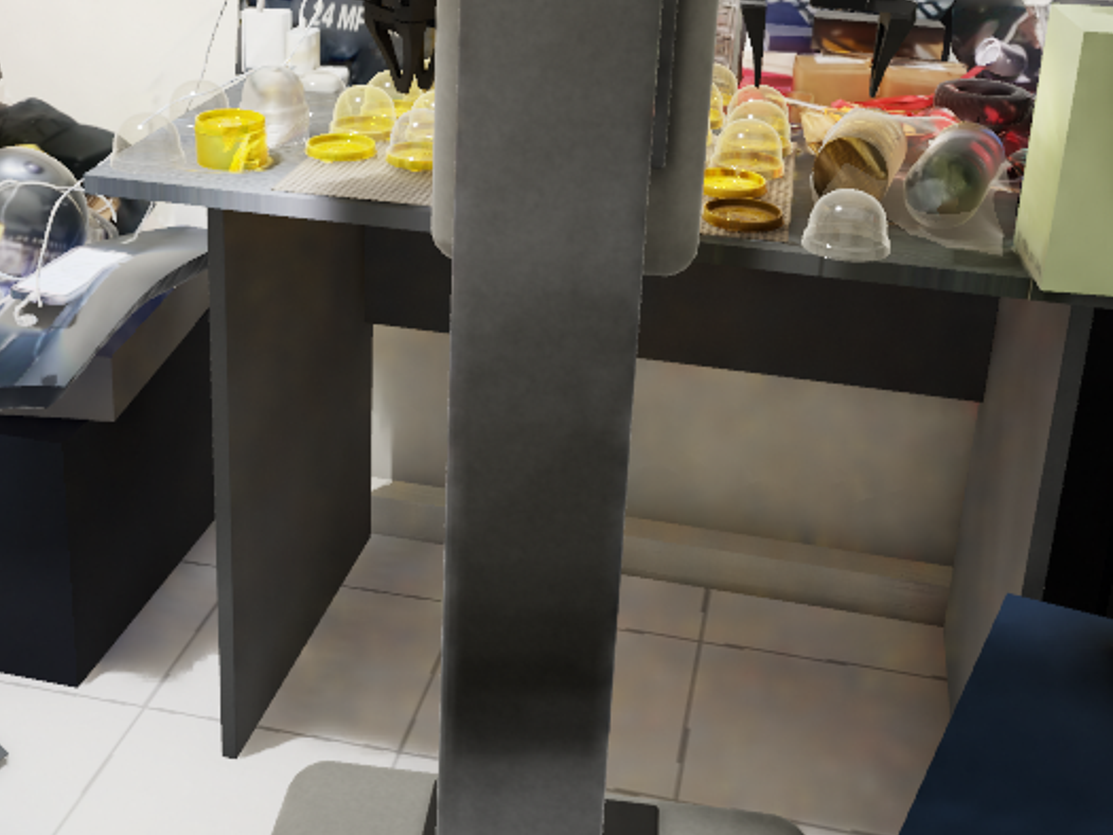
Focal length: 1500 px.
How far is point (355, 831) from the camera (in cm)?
128.7
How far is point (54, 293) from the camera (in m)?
1.607
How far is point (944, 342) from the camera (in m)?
1.758
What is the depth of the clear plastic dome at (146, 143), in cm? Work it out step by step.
Real size ≈ 5.9 cm
Edge pixels: (114, 143), (180, 143)
Size in the image = 180 - 114 = 66 px
Depth = focal length × real size / size in the image = 1500 × 5.9 / 66 = 134.1 cm
